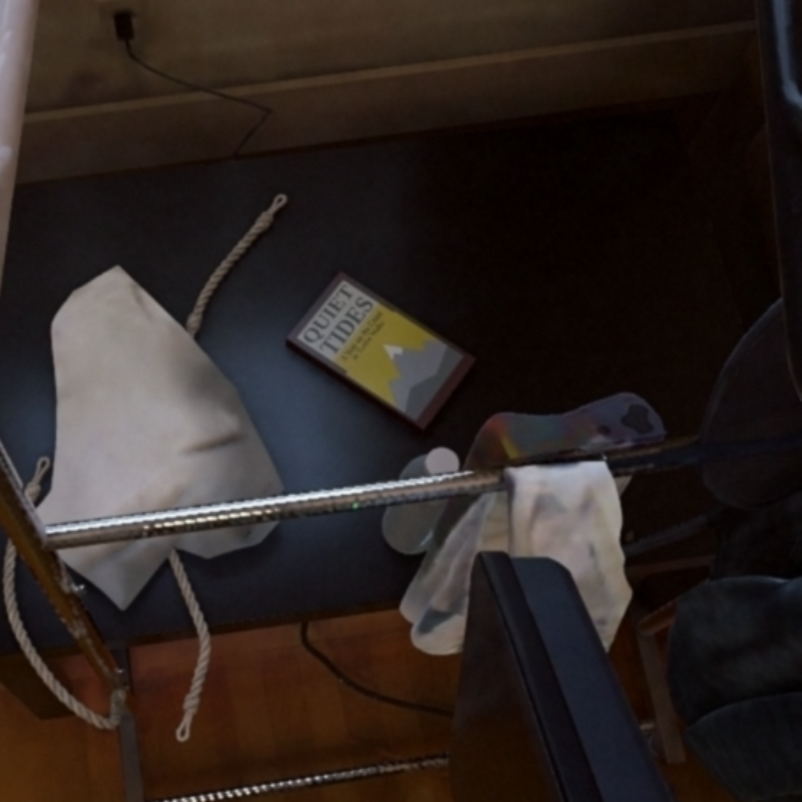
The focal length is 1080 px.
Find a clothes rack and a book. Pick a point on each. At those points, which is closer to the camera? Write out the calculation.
Clothes rack: at (7, 483), depth ~ 60.3 cm
Book: at (414, 362), depth ~ 119.4 cm
Depths: 60.3 < 119.4
Answer: clothes rack
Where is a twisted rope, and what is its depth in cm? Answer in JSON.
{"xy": [176, 564], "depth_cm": 112.9}
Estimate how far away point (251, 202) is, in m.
1.276
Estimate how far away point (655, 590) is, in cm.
147.1
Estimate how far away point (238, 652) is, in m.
1.575
